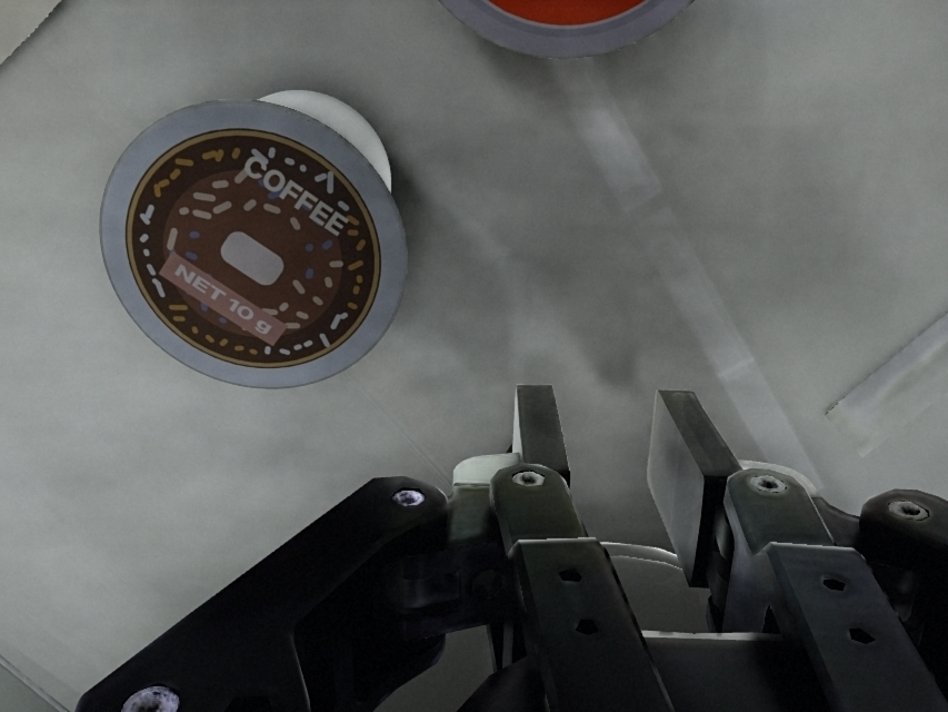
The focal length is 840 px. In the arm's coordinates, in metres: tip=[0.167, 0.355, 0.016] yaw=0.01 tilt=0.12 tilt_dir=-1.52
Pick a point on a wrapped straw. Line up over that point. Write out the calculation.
Wrapped straw: pixel (945, 339)
Going straight down, the gripper lands at: (582, 363)
Gap right in the picture ≈ 0.080 m
Gap up in the picture ≈ 0.010 m
Picture right, in the arm's axes = (cos(yaw), sin(yaw)) = (cos(0.01), sin(0.01)) = (1.000, 0.010)
Picture up, in the arm's axes = (-sin(yaw), cos(yaw)) = (-0.010, 1.000)
Move = gap right × picture right + gap up × picture up = 0.080 × (1.000, 0.010) + 0.010 × (-0.010, 1.000) = (0.080, 0.011) m
Goal = tip + move = (0.167, 0.355) + (0.080, 0.011) = (0.247, 0.366) m
Length of the move = √(0.080² + 0.011²) = 0.081 m
Lined up to begin with (within 0.02 m)? 0.081 ≥ 0.02, so no
